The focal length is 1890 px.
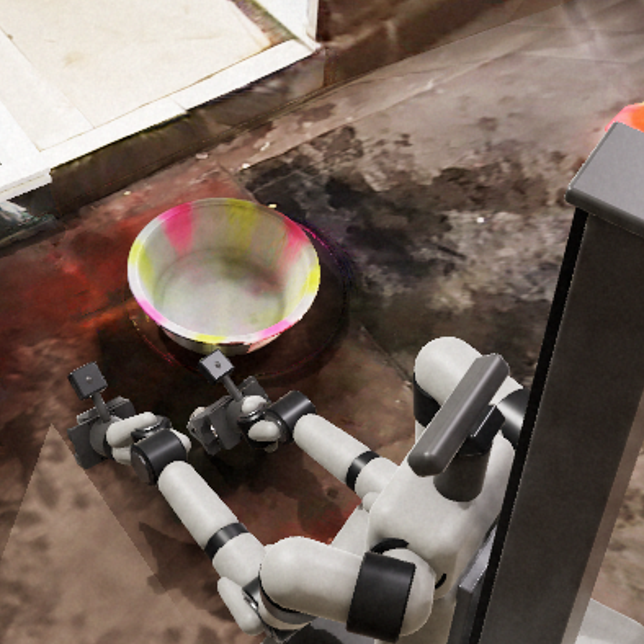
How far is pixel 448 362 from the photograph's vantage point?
2.367 metres

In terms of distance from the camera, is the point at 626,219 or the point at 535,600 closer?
the point at 626,219

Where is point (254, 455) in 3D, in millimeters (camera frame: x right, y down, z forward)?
(-108, 212, 3014)

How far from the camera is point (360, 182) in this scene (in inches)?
133.99

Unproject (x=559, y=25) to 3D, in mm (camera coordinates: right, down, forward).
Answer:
(464, -579, 3701)

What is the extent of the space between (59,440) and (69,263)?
369 mm

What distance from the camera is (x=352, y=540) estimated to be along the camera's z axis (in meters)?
2.684

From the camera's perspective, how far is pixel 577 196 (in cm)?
171.7

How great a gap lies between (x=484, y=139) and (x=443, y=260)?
312mm

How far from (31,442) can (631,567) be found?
37.90 inches

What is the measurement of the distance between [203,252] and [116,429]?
677 millimetres

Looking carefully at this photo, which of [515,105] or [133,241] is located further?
[515,105]

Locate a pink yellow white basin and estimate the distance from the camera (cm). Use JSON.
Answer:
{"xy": [188, 272], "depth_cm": 322.8}

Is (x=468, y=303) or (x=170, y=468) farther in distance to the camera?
(x=468, y=303)

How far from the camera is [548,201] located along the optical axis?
3402 mm

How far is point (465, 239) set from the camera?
3.332 m

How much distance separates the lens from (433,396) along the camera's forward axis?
2386 millimetres

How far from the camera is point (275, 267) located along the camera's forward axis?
3.235 m
